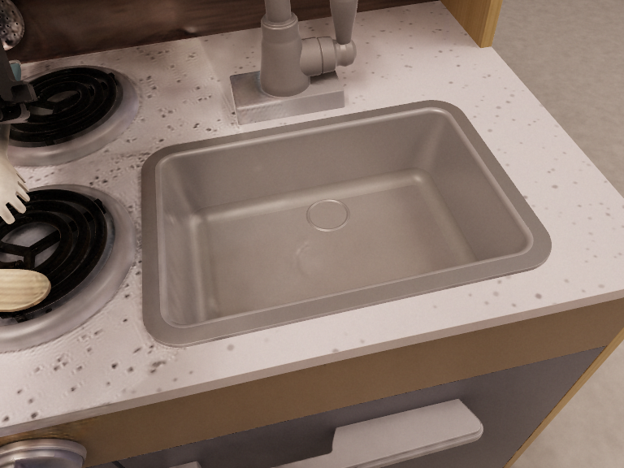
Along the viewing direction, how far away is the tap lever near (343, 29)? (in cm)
It's roughly 40.2 cm from the lens.
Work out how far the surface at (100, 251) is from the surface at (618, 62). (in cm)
roughly 168.4 cm
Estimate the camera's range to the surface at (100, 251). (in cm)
About 32.3 cm from the camera.
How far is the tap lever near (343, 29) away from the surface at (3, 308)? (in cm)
About 31.0 cm, straight-line.
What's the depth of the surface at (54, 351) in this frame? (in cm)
Somewhere near 29.7 cm.
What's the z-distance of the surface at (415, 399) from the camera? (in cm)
Around 38.2 cm.
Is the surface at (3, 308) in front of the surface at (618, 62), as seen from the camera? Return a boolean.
true
